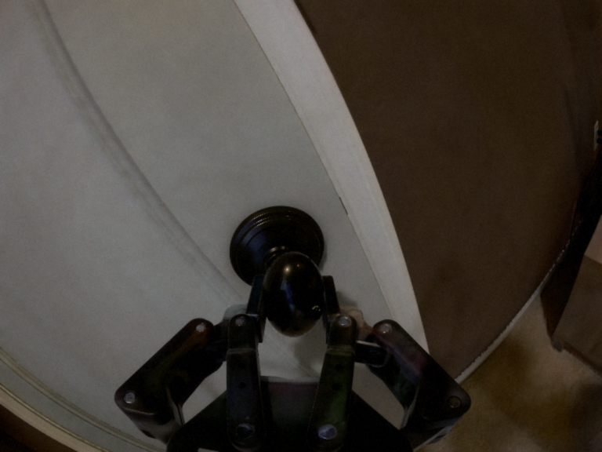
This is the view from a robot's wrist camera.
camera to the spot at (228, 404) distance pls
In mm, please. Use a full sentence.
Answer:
The distance between the lens and the spot at (228, 404) is 75 mm.
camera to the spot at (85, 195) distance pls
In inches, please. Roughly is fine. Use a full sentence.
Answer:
In this image, the depth of the spot at (85, 195) is roughly 6 in.
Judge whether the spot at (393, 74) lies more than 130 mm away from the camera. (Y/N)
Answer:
Y.
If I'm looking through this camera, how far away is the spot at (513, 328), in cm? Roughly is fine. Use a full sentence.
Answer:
The spot at (513, 328) has a depth from the camera of 74 cm.
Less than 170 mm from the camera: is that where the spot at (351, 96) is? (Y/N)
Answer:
N.
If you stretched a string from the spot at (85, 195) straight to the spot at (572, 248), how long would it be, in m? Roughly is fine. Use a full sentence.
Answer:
Between the spot at (85, 195) and the spot at (572, 248), the distance is 1.49 m.
